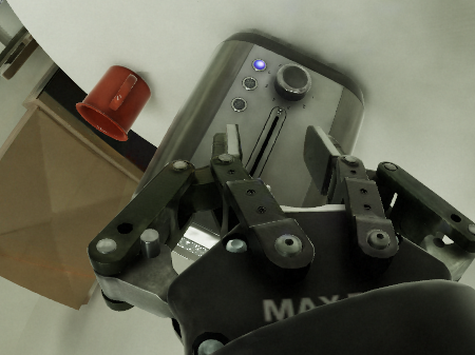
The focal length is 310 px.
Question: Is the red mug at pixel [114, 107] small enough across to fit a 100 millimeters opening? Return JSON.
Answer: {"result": true}

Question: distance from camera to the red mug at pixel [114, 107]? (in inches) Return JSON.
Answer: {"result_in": 15.4}

